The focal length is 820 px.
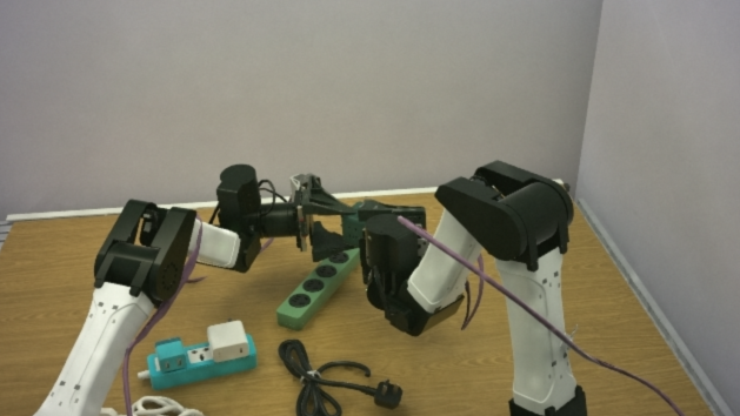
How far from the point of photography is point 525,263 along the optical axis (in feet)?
2.896

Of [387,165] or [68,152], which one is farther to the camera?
[387,165]

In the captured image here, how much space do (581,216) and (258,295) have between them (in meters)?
0.653

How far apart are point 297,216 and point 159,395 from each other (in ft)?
1.107

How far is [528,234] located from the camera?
34.02 inches

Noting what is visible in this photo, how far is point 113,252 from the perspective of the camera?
1.044m

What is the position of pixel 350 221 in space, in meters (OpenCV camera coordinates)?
(-0.031, 0.021, 1.292)

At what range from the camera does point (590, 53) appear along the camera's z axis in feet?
5.307

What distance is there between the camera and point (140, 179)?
1628mm

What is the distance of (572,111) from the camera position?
1.678 m

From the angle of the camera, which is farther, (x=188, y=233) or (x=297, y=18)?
(x=297, y=18)

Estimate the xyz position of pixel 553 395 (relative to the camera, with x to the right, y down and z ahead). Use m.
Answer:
(0.210, 0.214, 0.943)

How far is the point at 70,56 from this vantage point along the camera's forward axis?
1485 mm

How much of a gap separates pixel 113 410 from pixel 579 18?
1.084m

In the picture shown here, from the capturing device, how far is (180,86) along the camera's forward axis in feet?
5.057

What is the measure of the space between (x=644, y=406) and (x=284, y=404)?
0.511 metres

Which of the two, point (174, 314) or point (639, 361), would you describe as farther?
point (174, 314)
